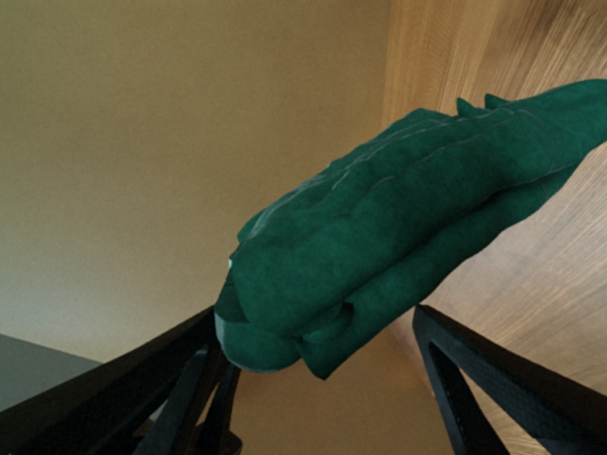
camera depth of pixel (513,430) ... 35.3 centimetres.
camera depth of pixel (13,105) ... 27.7 centimetres.
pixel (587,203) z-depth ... 16.6 centimetres.
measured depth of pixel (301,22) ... 28.9 centimetres.
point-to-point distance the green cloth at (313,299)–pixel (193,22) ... 35.5 centimetres.
